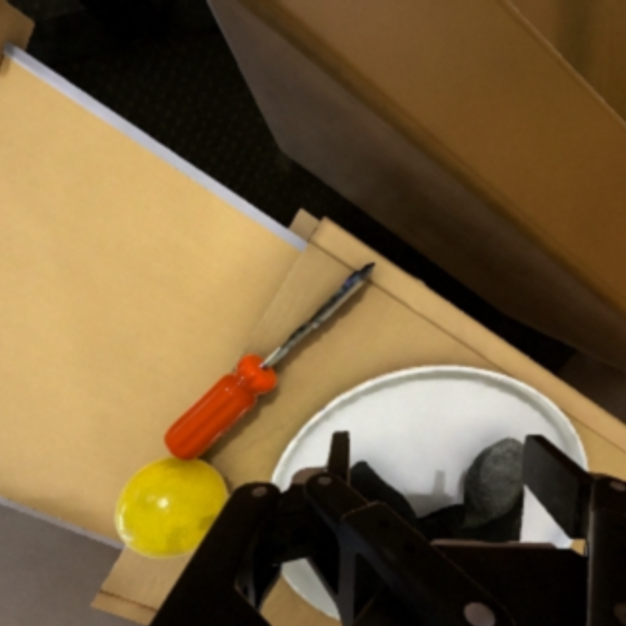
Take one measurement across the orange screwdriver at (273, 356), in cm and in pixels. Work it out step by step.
Physical size ≈ 18.8 cm
Opposite edges: (171, 453), (374, 262)
Apparent size = √((374 - 171)² + (453 - 262)²) = 279 px
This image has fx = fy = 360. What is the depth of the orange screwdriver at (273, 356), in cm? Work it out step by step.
Depth = focal length × physical size / apparent size = 360 × 18.8 / 279 = 24.3 cm
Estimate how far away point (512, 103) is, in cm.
25.0
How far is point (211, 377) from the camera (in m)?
0.301
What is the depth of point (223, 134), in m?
0.832
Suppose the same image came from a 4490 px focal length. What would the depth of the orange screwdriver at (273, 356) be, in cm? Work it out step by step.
Depth = focal length × physical size / apparent size = 4490 × 18.8 / 279 = 302.6 cm
